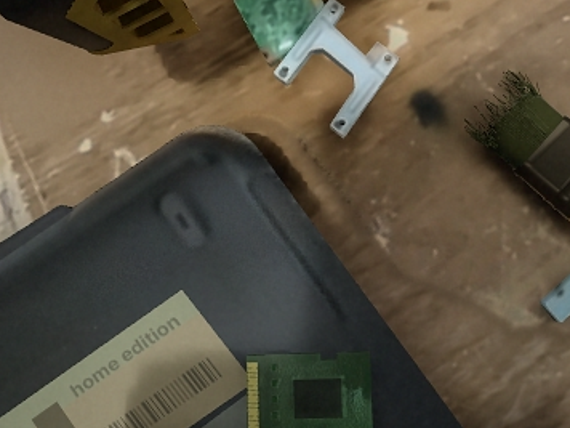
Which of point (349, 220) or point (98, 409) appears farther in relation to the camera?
point (349, 220)

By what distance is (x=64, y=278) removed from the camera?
4.21 inches

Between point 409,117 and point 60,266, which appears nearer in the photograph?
point 60,266

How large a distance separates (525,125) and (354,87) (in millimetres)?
55

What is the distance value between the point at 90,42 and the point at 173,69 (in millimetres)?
47

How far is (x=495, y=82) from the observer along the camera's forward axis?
0.130m

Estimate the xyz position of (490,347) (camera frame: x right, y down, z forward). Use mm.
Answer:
(66, 43, 120)

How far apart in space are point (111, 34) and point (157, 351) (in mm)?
75

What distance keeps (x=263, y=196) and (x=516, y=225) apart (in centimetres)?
8.3

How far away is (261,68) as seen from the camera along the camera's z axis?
0.461ft

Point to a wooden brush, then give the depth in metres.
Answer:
[559, 146], 0.117 metres

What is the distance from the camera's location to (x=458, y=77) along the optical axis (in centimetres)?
13.2

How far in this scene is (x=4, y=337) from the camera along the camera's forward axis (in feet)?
0.350

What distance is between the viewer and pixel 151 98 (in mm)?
144

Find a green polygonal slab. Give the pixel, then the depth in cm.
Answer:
[285,12], 13.9 cm

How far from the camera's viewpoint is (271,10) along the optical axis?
13.9 cm

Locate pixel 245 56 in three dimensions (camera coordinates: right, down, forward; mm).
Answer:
(-12, -52, 142)

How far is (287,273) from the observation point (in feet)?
0.329

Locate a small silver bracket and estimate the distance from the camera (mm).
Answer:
(369, 84), 132 mm
